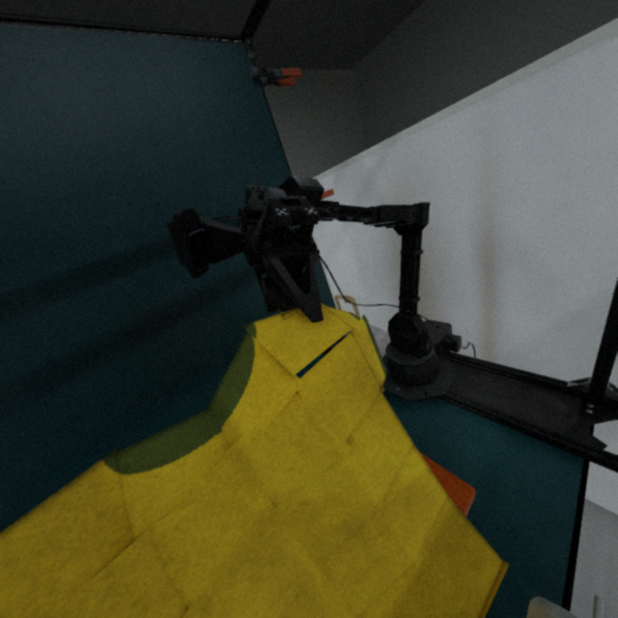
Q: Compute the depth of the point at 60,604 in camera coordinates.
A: 0.128 m
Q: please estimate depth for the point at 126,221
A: 0.526 m
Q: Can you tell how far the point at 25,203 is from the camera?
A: 0.432 m
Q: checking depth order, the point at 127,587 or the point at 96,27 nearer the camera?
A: the point at 127,587
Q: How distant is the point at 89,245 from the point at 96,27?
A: 0.451 m
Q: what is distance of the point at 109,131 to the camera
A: 0.489 m
